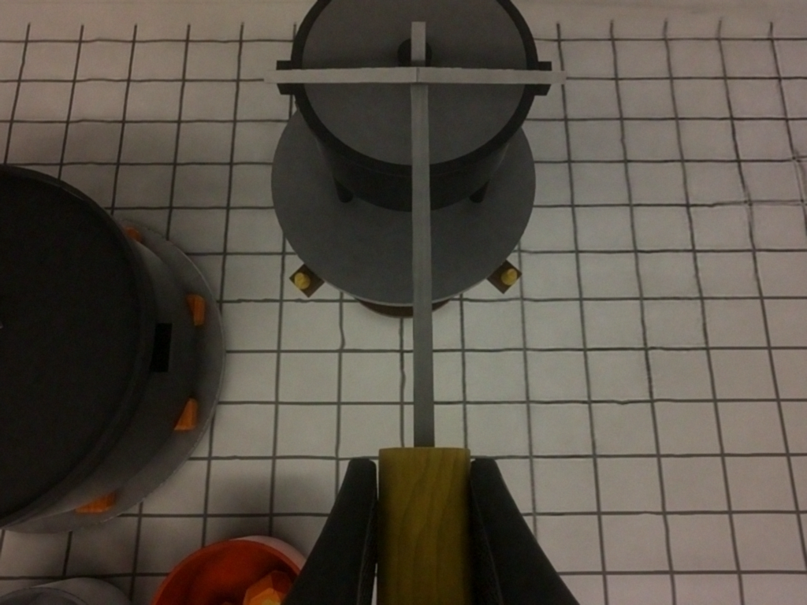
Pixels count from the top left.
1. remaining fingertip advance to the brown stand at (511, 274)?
15.9 centimeters
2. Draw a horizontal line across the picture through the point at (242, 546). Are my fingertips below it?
No
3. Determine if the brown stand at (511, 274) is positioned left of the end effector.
No
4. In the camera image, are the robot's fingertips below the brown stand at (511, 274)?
Yes
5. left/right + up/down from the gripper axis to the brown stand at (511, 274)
Right by 5.3 centimeters and down by 2.5 centimeters
